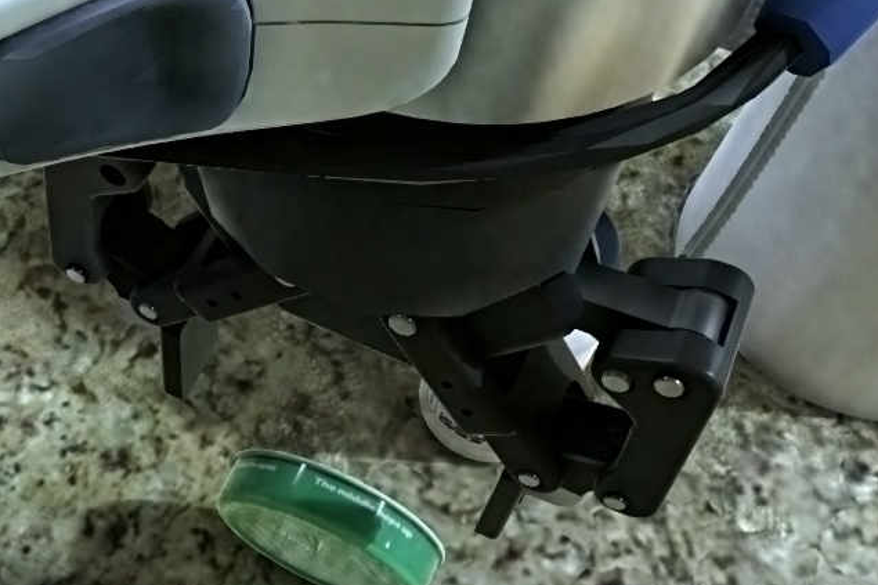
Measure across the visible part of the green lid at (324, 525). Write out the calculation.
Actual size: about 6.8 cm
Edge pixels: (228, 477), (431, 579)
Size in the image = sqrt((431 - 228)^2 + (579 - 477)^2) = 227 px
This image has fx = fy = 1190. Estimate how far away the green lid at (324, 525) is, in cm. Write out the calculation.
Depth = focal length * actual size / size in the image = 1190 * 6.8 / 227 = 35.6 cm
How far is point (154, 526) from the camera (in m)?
0.41
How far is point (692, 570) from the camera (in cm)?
41.0
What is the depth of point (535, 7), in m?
0.13
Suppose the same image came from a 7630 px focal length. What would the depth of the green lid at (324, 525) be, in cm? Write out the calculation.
Depth = focal length * actual size / size in the image = 7630 * 6.8 / 227 = 228.6 cm
